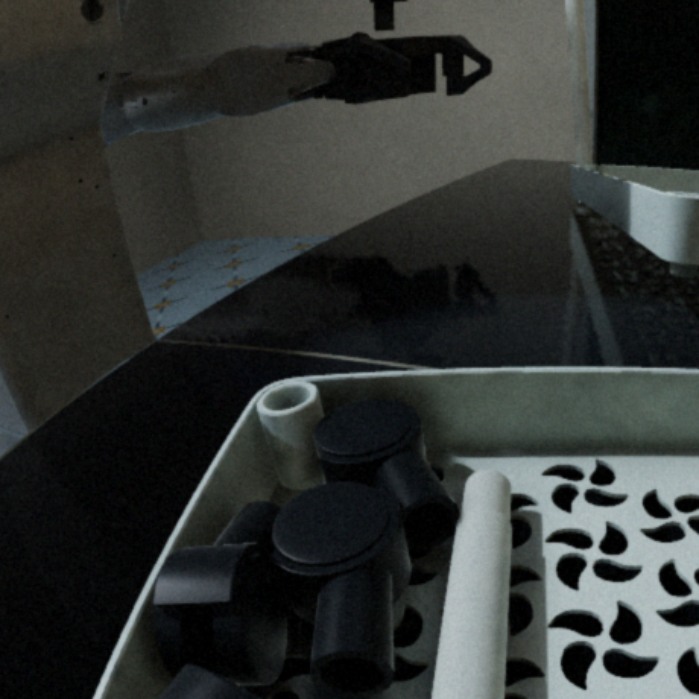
The distance from the camera to the point at (105,604) is 171 millimetres.
Relative to the camera, the black castor near (318,544) sits at a depth of 130 millimetres.
From the lens, the point at (480,582) is about 119 millimetres away.
The camera is separated from the point at (332,528) by 134 millimetres.
The camera sees the point at (418,91) at a depth of 629 millimetres.
Between the point at (452,43) and the point at (222,476), the object deeper in the scene is the point at (452,43).
